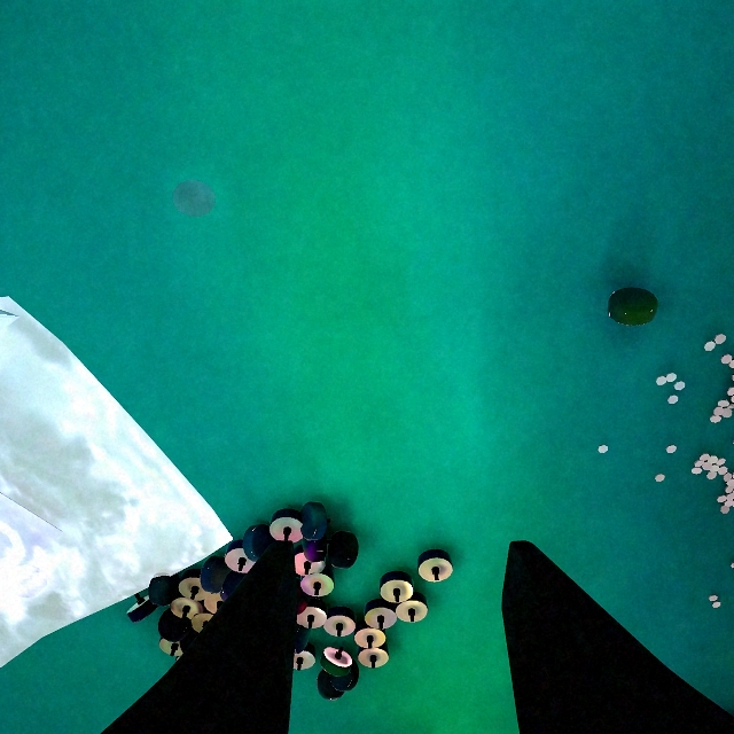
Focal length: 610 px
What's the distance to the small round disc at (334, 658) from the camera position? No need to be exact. 0.17 meters
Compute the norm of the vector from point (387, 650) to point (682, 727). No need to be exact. 0.13 meters
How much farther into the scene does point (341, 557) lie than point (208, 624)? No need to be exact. 0.08 meters
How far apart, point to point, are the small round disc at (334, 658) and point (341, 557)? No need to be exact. 0.04 meters
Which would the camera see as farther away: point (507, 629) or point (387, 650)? point (387, 650)
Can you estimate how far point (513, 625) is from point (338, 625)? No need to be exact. 0.08 meters
